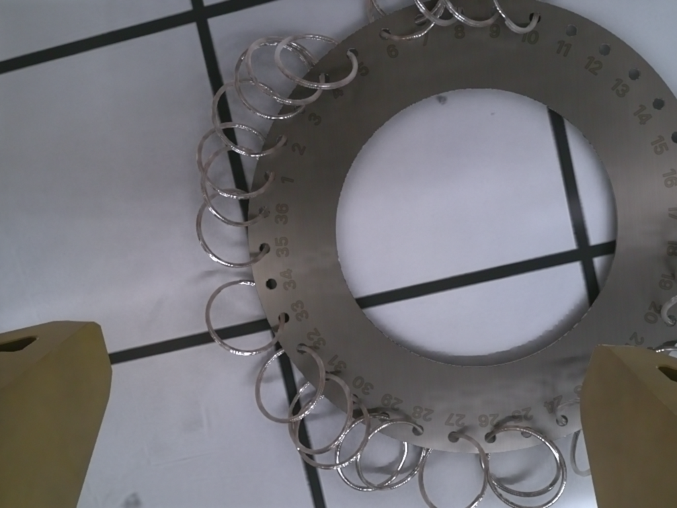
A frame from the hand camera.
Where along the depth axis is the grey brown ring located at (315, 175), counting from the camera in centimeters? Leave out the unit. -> 19.5
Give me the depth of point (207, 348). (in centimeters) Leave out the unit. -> 20.7
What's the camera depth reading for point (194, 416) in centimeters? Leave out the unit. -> 20.9
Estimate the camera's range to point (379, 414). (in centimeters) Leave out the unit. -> 19.8
